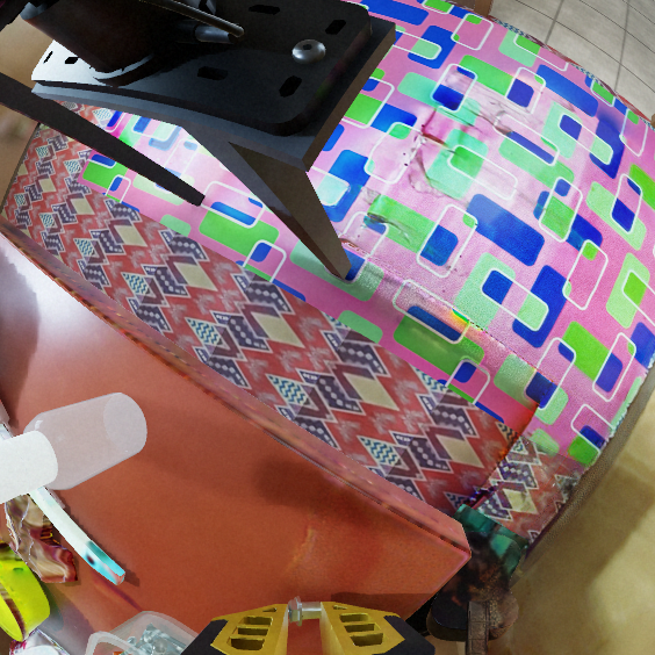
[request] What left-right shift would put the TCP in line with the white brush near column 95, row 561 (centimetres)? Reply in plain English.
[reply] The lateral shift required before the jaws line up with the white brush near column 95, row 561 is 12.2 centimetres to the left.
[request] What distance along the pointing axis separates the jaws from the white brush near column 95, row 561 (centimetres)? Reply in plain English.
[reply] The approach-axis offset between the TCP and the white brush near column 95, row 561 is 3.6 centimetres.
